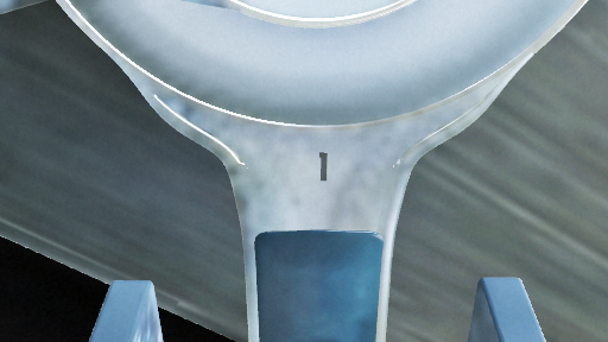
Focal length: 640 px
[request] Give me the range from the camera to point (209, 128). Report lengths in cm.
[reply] 10.0 cm.
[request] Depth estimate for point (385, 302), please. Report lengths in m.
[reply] 0.121 m, roughly.
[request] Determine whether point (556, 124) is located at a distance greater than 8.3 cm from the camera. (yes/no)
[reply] Yes
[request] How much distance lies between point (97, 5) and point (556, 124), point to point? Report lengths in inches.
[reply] Looks like 4.2 in.
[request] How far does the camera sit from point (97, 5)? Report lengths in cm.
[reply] Somewhere near 9.6 cm.
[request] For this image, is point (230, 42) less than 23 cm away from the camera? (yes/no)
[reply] Yes
